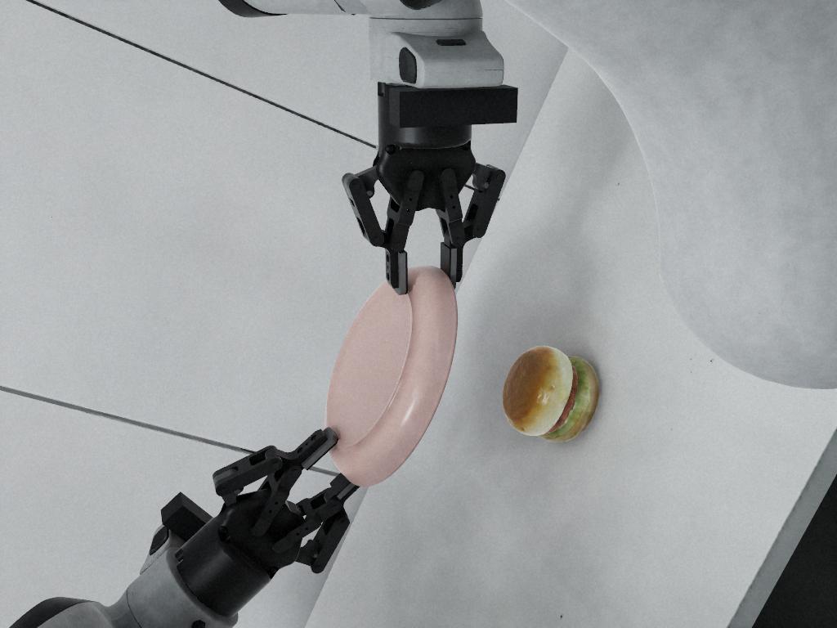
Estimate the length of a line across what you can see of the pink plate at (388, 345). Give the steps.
Real size ≈ 19.2 cm
Edge pixels: (353, 483), (426, 265)
Size in the image = √((426 - 353)² + (483 - 265)²) = 230 px
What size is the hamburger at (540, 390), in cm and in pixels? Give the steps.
Real size ≈ 8.9 cm
Edge pixels: (506, 378), (595, 411)
Size in the image = √((595 - 506)² + (411 - 378)²) = 95 px
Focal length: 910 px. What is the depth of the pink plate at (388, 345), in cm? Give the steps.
Distance from the camera = focal length · real size / size in the image = 910 · 19.2 / 230 = 76.0 cm
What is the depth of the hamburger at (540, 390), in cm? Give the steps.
Distance from the camera = focal length · real size / size in the image = 910 · 8.9 / 95 = 85.3 cm
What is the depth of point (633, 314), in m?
0.829
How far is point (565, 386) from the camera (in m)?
0.811
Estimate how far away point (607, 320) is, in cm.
86.0
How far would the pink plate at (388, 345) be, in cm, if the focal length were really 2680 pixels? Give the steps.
Distance from the camera = focal length · real size / size in the image = 2680 · 19.2 / 230 = 223.7 cm
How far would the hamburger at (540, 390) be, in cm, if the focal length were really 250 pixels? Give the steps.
Distance from the camera = focal length · real size / size in the image = 250 · 8.9 / 95 = 23.4 cm
